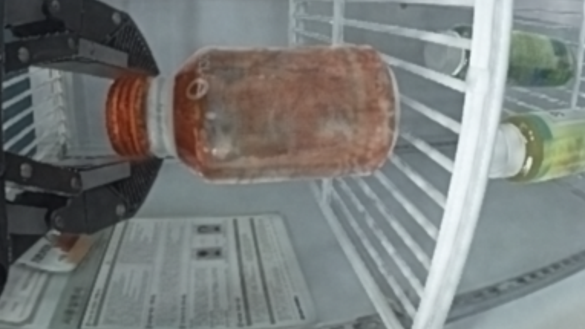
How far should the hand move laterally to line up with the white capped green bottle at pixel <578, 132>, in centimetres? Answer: Should be 29.8 centimetres right.
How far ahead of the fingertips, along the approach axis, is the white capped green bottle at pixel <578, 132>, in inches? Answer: 2.9 inches from the fingertips.
